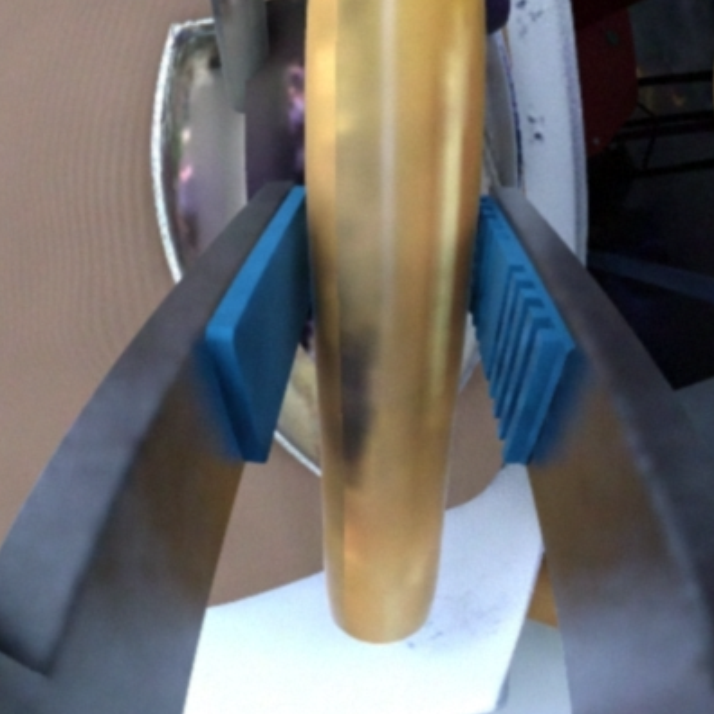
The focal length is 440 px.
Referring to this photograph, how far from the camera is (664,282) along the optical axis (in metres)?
0.583

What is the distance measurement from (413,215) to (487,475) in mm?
190

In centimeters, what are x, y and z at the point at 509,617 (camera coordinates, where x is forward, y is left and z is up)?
(27.8, -11.1, -20.1)

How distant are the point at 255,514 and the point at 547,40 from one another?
0.267 meters

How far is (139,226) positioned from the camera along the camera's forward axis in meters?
0.155

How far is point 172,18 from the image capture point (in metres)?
0.125

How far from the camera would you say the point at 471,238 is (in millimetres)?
66

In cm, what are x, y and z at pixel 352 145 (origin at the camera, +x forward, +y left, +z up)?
(5.5, 0.1, 2.9)

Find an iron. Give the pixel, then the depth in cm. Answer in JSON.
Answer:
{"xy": [435, 89], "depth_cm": 5.1}

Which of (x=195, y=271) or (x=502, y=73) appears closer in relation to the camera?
(x=195, y=271)

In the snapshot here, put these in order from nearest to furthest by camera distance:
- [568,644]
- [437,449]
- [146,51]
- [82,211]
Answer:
[568,644] < [437,449] < [146,51] < [82,211]

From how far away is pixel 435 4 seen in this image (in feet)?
0.149

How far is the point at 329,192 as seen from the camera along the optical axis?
0.199 ft

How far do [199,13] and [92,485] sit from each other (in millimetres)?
179

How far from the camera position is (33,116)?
130mm

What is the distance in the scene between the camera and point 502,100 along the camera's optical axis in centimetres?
12.9

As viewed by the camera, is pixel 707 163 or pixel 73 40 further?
pixel 707 163

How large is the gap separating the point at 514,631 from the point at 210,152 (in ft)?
1.223
